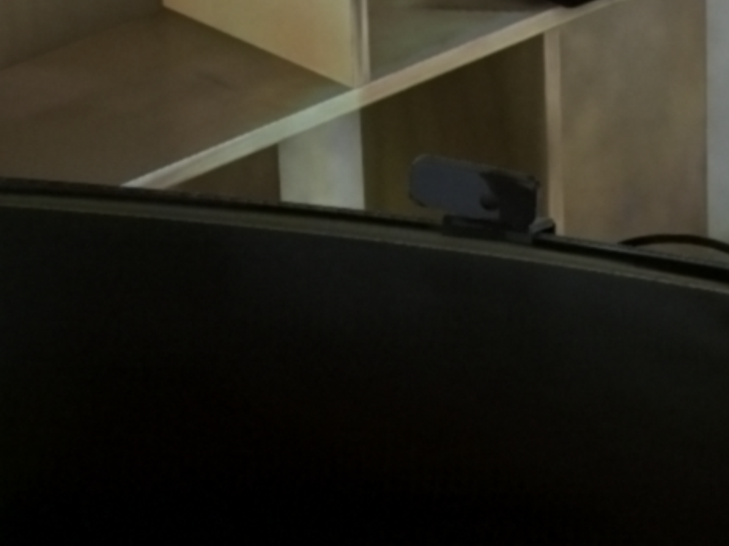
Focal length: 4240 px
- Distance between the webcam seen at (x=444, y=180) and the black curved monitor seen at (x=177, y=379) please
- 0.25 meters
- Distance between the spot at pixel (x=118, y=329) and the spot at pixel (x=425, y=236) please
- 0.23 meters
- Distance between the spot at pixel (x=715, y=427) and the spot at pixel (x=114, y=247) please
- 0.43 meters
- Distance between the spot at pixel (x=211, y=87) and the spot at pixel (x=293, y=49) please
- 0.07 meters
- Let me know the depth of the webcam seen at (x=444, y=180).
- Approximately 2.80 meters.
- What is the depth value of the spot at pixel (x=118, y=329)?
- Estimated at 2.90 meters.
- The black curved monitor seen at (x=177, y=379): less than 6 meters from camera?
- Yes.
